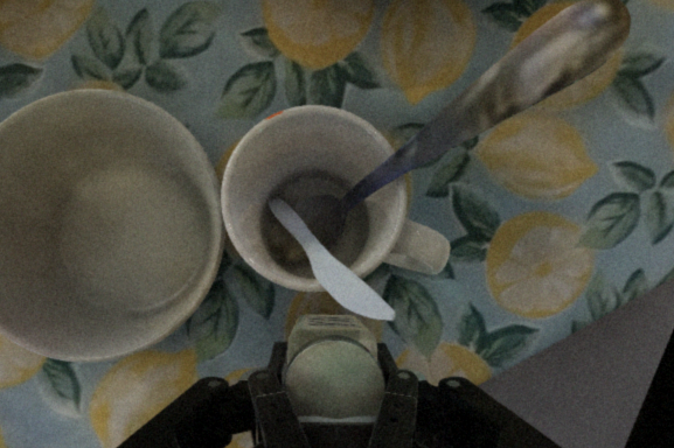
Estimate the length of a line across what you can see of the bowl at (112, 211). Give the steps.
Real size ≈ 14.8 cm
Edge pixels: (70, 91), (104, 361)
Size in the image = √((104 − 70)² + (361 − 91)²) = 272 px
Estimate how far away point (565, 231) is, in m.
0.269
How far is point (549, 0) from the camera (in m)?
0.271
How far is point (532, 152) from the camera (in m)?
0.270
